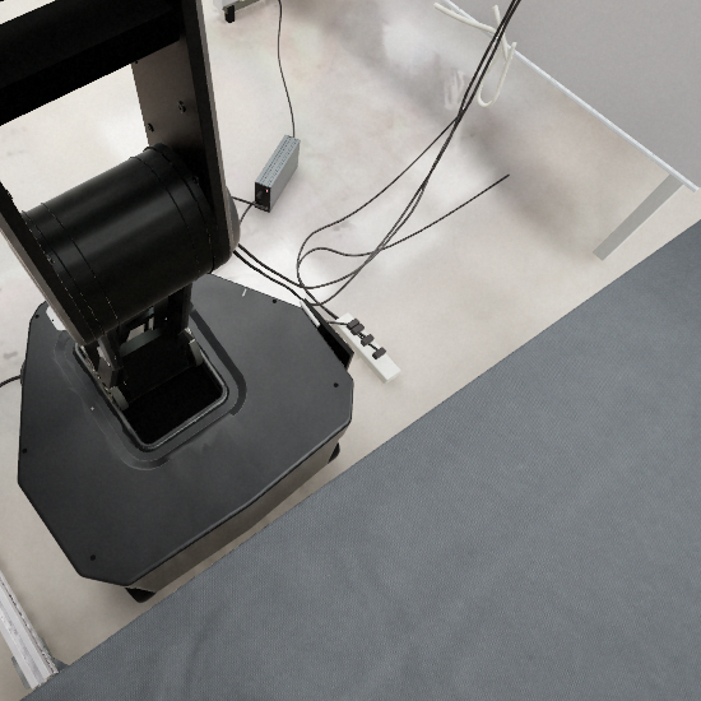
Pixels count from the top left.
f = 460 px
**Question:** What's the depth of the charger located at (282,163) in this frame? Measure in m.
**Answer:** 1.461 m.

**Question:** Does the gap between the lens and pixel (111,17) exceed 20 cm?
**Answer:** yes

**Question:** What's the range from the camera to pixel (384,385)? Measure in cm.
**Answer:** 126.8 cm or so.

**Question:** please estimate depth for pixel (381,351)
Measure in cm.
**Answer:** Somewhere near 126.0 cm.

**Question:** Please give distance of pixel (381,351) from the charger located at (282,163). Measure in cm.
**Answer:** 65.4 cm

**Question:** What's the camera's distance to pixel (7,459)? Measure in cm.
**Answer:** Roughly 95.7 cm.

